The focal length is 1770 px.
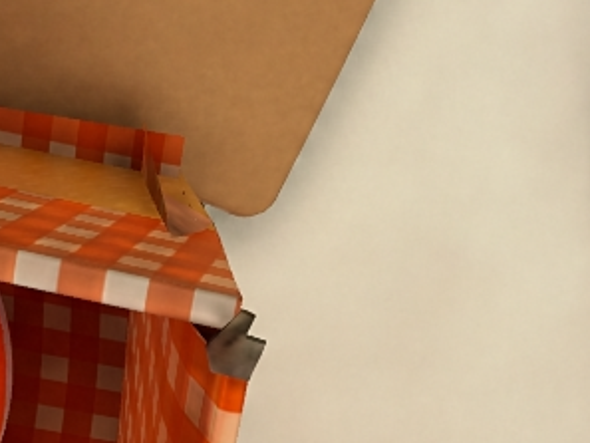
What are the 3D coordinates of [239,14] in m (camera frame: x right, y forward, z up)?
(-0.009, 0.297, 0.035)

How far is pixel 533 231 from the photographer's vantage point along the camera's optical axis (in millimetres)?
334

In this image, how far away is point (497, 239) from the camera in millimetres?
334

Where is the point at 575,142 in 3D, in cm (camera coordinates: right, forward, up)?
(5.2, 32.7, 1.5)

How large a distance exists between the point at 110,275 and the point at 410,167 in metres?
0.13

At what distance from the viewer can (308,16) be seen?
11.73 inches

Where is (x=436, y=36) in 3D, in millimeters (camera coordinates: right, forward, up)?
(25, 318, 33)

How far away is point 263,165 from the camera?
30.8cm

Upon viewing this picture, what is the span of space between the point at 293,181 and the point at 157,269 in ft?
0.38

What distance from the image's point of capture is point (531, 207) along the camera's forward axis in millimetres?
332

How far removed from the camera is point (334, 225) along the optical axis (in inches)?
13.04

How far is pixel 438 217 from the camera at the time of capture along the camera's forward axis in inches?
13.05

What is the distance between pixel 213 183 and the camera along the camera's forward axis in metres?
0.31

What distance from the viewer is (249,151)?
30.7 cm
